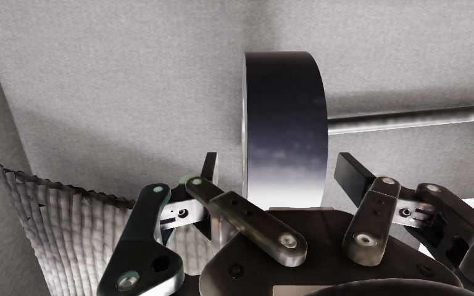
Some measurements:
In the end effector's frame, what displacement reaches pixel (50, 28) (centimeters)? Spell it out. left by twenty-three centimetres, up by ten centimetres and forward by twelve centimetres
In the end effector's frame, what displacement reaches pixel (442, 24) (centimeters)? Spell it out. right by nineteen centimetres, up by ten centimetres and forward by eleven centimetres
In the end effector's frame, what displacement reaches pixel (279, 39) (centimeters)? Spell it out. right by two centimetres, up by nine centimetres and forward by eleven centimetres
